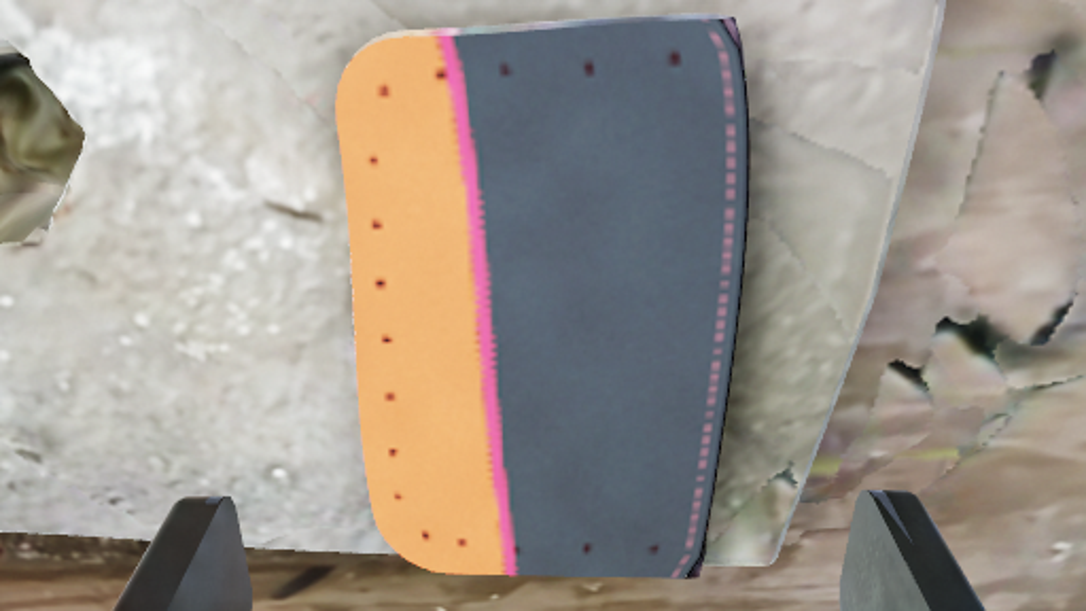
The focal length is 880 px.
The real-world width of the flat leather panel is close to 7 cm.
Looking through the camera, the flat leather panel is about 16 cm away.
